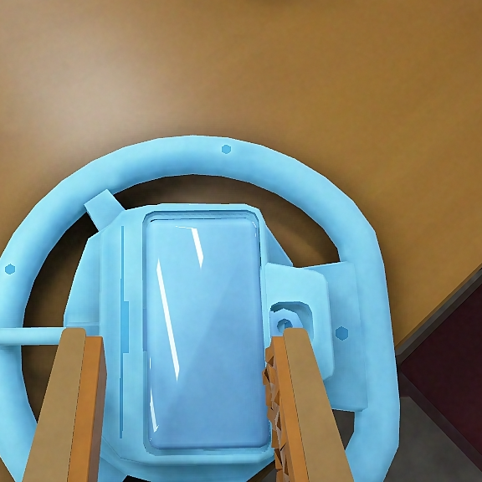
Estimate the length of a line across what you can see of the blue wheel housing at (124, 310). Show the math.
Physical span ≈ 7.9 cm
Edge pixels: (124, 147), (124, 479)
Apparent span = 479 - 147 = 332 px
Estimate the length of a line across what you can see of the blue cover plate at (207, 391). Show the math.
Physical span ≈ 4.8 cm
Edge pixels: (196, 219), (209, 448)
Apparent span = √((209 - 196)² + (448 - 219)²) = 229 px
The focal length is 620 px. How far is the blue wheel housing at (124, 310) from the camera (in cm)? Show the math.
Depth = focal length · physical span / apparent span = 620 · 7.9 / 332 = 14.8 cm
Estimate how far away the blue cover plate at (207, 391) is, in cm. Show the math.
Depth = focal length · physical span / apparent span = 620 · 4.8 / 229 = 13.0 cm
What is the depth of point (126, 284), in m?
0.134
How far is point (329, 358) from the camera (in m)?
0.130
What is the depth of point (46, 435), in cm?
9.6
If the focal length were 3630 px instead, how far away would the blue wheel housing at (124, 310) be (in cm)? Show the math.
Depth = focal length · physical span / apparent span = 3630 · 7.9 / 332 = 86.4 cm
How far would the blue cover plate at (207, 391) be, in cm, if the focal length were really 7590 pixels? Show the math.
Depth = focal length · physical span / apparent span = 7590 · 4.8 / 229 = 159.1 cm
